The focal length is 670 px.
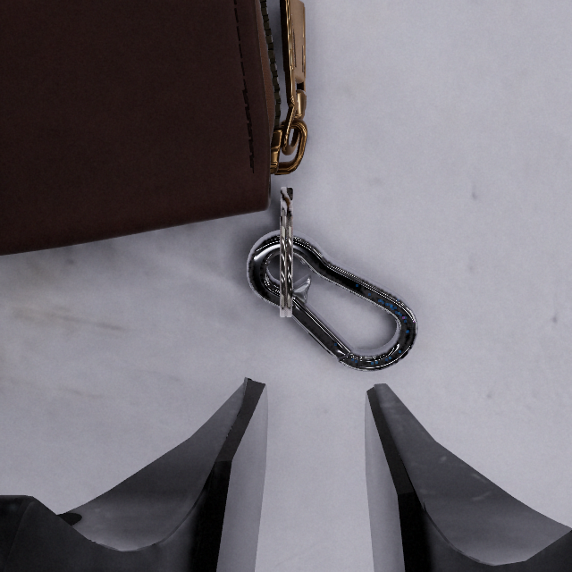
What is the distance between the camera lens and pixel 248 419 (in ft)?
0.38

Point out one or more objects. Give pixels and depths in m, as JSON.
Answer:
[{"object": "silver split key ring", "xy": [289, 279], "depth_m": 0.138}]

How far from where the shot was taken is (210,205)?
0.14 metres

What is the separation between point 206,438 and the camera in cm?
10.9

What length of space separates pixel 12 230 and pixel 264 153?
0.178 ft

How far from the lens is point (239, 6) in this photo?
4.74 inches

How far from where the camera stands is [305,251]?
6.29 inches

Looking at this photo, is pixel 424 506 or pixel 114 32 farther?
pixel 114 32

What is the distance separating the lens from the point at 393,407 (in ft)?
0.41

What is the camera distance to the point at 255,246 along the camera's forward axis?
0.526 feet

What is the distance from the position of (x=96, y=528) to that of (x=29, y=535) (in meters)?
0.04

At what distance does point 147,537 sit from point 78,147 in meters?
0.09

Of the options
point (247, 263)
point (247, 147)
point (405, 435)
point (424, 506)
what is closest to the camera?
point (424, 506)

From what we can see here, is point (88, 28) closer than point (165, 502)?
No

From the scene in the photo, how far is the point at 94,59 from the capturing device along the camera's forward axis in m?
0.12

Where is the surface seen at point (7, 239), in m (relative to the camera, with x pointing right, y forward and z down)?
(-0.057, 0.137, -0.010)

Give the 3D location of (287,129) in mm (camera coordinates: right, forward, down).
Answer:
(0, 138, -32)
